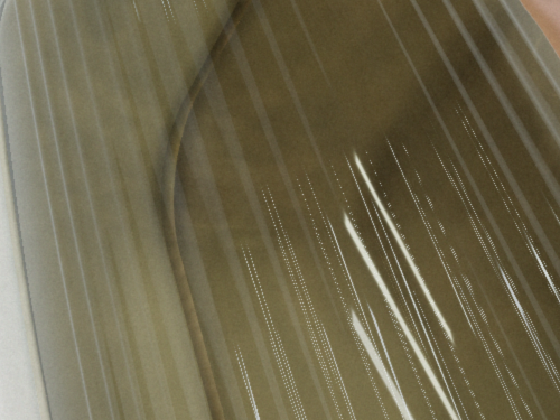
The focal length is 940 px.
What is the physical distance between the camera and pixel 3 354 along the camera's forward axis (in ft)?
0.83

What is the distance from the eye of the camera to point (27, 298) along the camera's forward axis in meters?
0.25

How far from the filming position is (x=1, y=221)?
0.862ft

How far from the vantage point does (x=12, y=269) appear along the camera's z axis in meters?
0.25

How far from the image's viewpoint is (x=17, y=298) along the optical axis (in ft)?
0.81

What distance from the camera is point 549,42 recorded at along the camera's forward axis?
0.24 metres

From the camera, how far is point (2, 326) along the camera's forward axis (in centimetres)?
25.4
